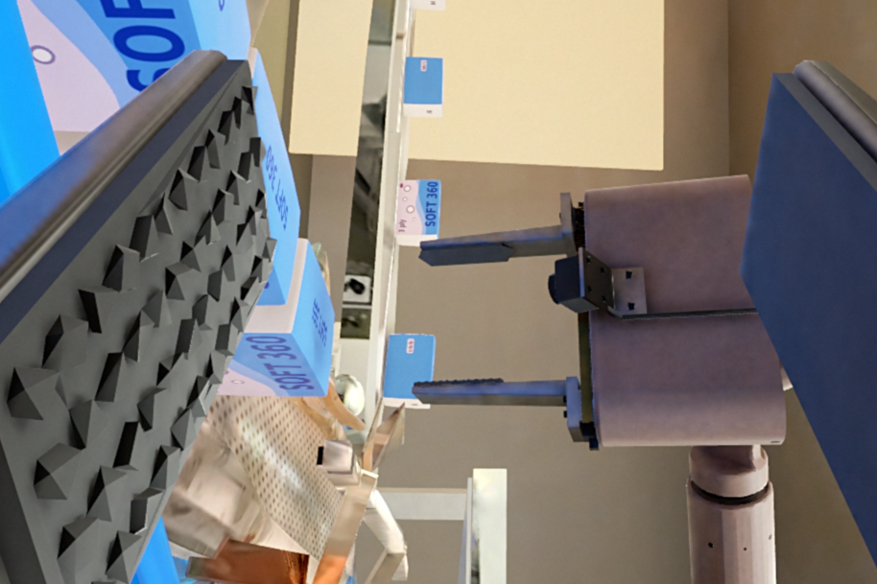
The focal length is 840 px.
**Question:** how far left or right do the fingers have to go to be in line with the spot at column 550, row 382
Measure in cm.
**Answer:** For the fingers to line up with the spot at column 550, row 382, the hand should shift 2.4 centimetres right.

**Question:** What's the range from the camera to the spot at column 508, row 257 in cm?
**Answer:** The camera sees the spot at column 508, row 257 at a depth of 51.3 centimetres.

**Question:** What's the image-vertical offset of the spot at column 508, row 257 from the gripper's line in the wrist camera in cm?
**Answer:** The TCP, moving up or down in the tool frame to center on the spot at column 508, row 257, needs to go 22.9 centimetres down.

**Question:** Is the spot at column 550, row 382 still farther away than 36 centimetres along the line the tool tip is pointing? Return a boolean.
**Answer:** False

**Question:** how far ahead along the gripper direction is the spot at column 79, row 98
Measure in cm.
**Answer:** Moving straight along its axis, the tool tip reaches the level of the spot at column 79, row 98 after 18.0 centimetres.

**Question:** Relative to my gripper, is the spot at column 79, row 98 on the left or the right?
**Answer:** With respect to the fingers, the spot at column 79, row 98 is located on the left.

